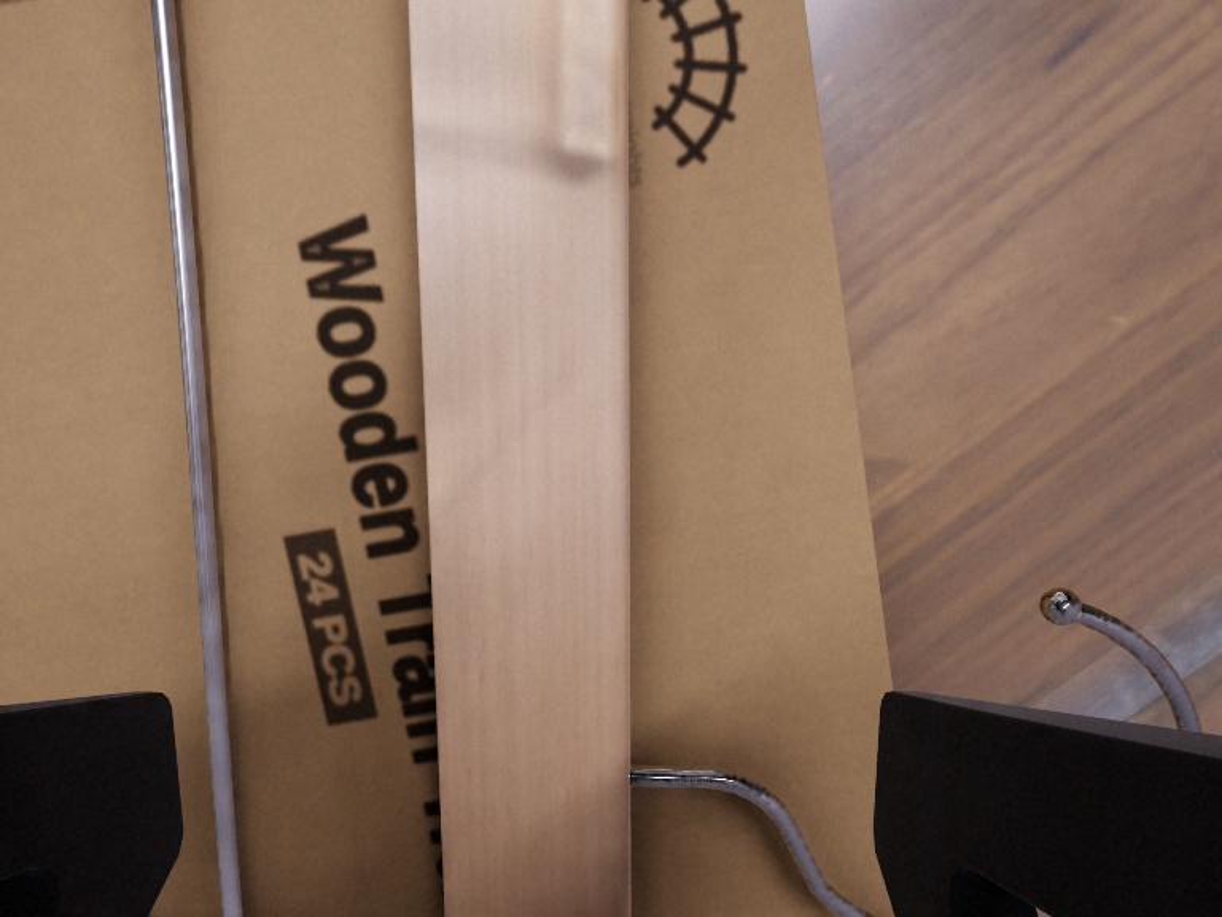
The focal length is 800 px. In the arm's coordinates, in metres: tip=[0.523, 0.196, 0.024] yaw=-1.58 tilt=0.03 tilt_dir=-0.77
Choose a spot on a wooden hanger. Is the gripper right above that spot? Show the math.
Wooden hanger: pixel (548, 749)
Going straight down, the gripper lands at: (555, 597)
Error right in the image: about -0.001 m
Error up in the image: about -0.022 m
Image right, in the arm's axes = (cos(yaw), sin(yaw)) = (cos(-1.58), sin(-1.58)) = (-0.009, -1.000)
Image up, in the arm's axes = (-sin(yaw), cos(yaw)) = (1.000, -0.009)
Move = error right * image right + error up * image up = -0.001 * (-0.009, -1.000) + (-0.022) * (1.000, -0.009) = (-0.022, 0.001) m
Target = tip + move = (0.523, 0.196) + (-0.022, 0.001) = (0.501, 0.197) m
Length of the move = sqrt((-0.022)^2 + 0.001^2) = 0.022 m
Lined up (within 0.02 m)? 0.022 >= 0.02, so no
